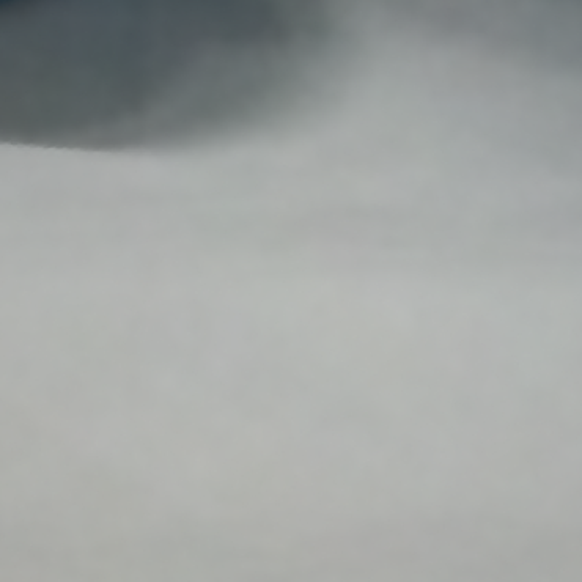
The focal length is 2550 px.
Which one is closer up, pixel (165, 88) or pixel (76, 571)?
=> pixel (76, 571)
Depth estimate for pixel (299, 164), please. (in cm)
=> 36.3
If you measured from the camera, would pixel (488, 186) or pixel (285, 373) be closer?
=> pixel (285, 373)
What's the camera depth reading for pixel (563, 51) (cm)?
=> 41.8
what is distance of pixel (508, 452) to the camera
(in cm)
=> 31.6
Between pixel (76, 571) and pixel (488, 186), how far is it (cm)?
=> 11.8
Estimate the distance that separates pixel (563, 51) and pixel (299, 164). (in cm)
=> 7.3
